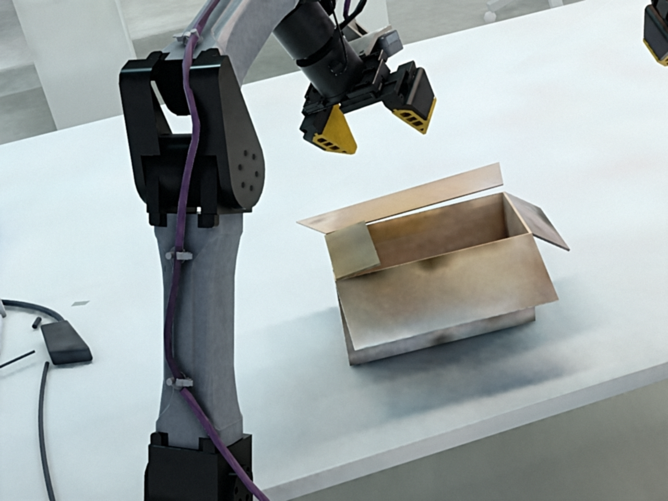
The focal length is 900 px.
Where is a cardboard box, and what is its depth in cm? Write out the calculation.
Pixel: (474, 273)
Endpoints: (336, 294), (556, 229)
Apparent span = √((556 - 336)² + (294 - 229)²) = 229 px
Real span ≈ 27.5 cm
Distance from the camera = focal length · real span / apparent span = 900 · 27.5 / 229 = 108.1 cm
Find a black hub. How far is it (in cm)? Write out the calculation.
Pixel: (71, 346)
Endpoints: (47, 349), (81, 337)
Apparent span = √((81 - 47)² + (349 - 337)²) = 36 px
Real span ≈ 4.5 cm
Distance from the camera = focal length · real span / apparent span = 900 · 4.5 / 36 = 112.5 cm
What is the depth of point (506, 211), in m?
1.105
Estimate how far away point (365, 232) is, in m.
1.060
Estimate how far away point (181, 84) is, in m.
0.734
